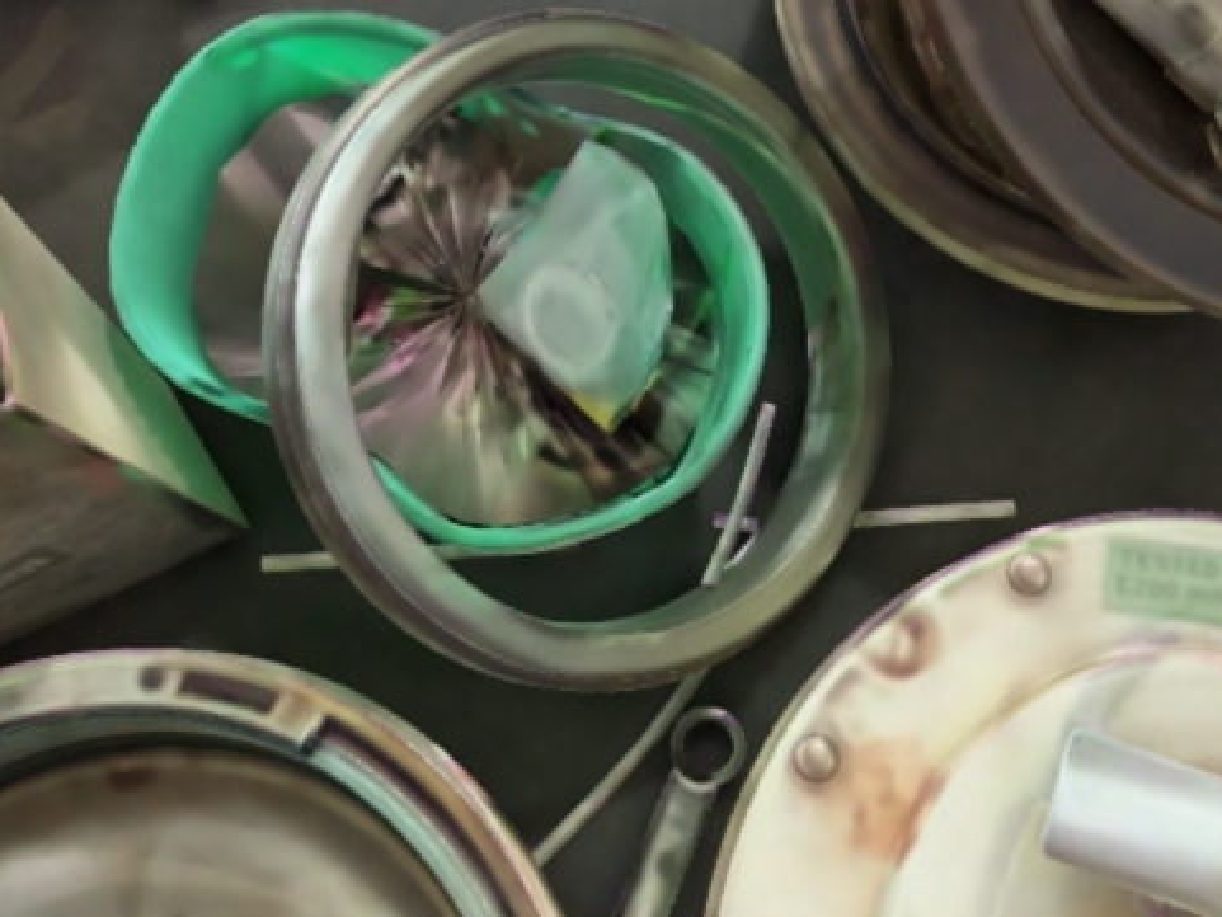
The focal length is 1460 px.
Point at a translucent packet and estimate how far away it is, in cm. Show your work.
Pixel: (590, 328)
Opposite edges: (538, 368), (660, 203)
Apparent size = sqrt((660 - 538)**2 + (368 - 203)**2) = 205 px
Physical size ~ 5.0 cm
Depth = focal length * physical size / apparent size = 1460 * 5.0 / 205 = 35.6 cm
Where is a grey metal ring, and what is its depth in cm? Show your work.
Pixel: (821, 478)
Opposite edges: (576, 10), (576, 690)
Apparent size = 690 - 10 = 680 px
Physical size ~ 15.3 cm
Depth = focal length * physical size / apparent size = 1460 * 15.3 / 680 = 32.9 cm
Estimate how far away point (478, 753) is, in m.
0.354
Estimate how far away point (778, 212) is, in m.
0.383
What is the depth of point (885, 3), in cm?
42.1
